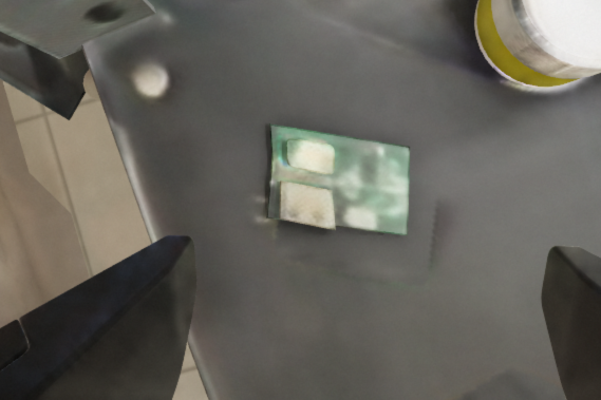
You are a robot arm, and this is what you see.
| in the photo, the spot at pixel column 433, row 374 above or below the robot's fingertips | Below |
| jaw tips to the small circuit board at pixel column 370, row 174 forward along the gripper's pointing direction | 0.076 m |
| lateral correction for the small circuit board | 0.004 m to the right |
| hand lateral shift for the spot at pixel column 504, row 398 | 0.041 m to the right |
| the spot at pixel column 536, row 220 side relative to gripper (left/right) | Right |
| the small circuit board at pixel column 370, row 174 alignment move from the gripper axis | 0.004 m to the right, 0.015 m down |
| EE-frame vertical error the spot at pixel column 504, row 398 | 0.071 m down |
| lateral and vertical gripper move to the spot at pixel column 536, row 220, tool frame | 0.048 m to the right, 0.026 m down |
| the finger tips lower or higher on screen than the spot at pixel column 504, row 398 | Higher |
